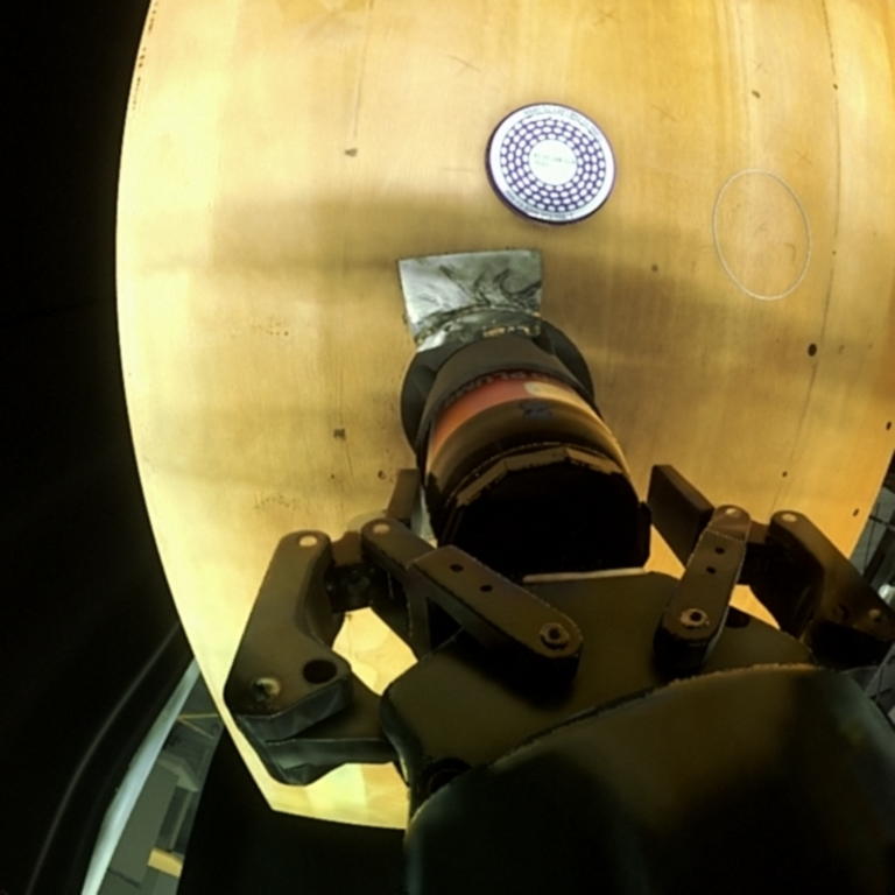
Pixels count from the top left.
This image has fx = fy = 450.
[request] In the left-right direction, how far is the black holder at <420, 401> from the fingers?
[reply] 0.048 metres left, approximately.
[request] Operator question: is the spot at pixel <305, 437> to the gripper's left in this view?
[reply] Yep.
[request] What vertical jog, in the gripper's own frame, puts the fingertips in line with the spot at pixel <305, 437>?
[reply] It's 0.013 metres down in the gripper's frame.
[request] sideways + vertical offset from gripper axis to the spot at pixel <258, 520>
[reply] The gripper should go 0.156 metres left and 0.070 metres down.
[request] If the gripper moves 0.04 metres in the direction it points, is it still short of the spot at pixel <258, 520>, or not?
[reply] Yep.
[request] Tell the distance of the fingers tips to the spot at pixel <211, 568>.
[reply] Roughly 0.248 metres.
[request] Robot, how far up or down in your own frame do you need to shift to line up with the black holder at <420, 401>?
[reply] Jog 0.010 metres up.
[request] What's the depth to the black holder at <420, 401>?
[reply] Estimated at 0.233 metres.
